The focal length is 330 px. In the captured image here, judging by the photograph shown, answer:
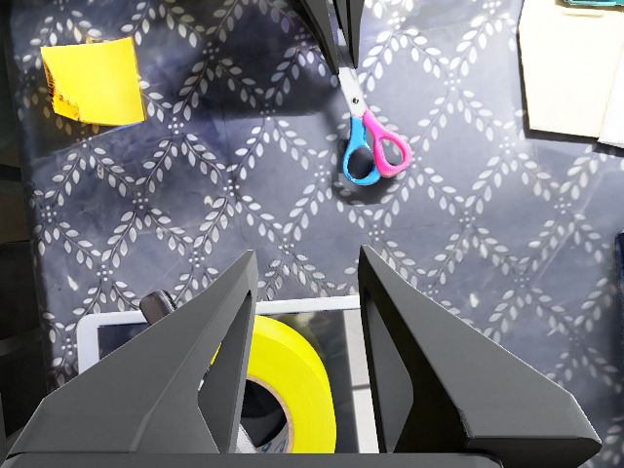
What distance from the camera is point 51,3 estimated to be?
0.296 m

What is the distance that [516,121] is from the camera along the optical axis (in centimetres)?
29.5

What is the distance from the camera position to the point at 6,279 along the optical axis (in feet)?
2.157

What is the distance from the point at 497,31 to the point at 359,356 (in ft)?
1.003

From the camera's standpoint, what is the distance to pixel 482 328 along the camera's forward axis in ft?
1.009

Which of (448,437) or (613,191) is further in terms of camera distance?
(613,191)

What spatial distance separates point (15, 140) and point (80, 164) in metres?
0.443

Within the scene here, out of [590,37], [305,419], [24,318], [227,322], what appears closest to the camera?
[227,322]

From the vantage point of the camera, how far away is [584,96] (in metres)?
0.287

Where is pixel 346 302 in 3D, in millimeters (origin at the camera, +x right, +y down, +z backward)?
(27, 55, -261)

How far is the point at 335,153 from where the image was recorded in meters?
0.301

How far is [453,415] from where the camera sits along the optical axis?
0.156 ft

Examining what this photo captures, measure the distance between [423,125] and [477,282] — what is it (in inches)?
6.02

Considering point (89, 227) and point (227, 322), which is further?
point (89, 227)

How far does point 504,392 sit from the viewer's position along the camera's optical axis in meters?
0.049

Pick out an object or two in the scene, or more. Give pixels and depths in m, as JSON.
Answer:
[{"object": "yellow sticky note", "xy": [88, 71], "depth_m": 0.289}]

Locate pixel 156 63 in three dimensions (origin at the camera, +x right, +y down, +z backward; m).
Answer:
(-0.141, -0.154, -0.298)

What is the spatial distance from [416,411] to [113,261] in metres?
0.313
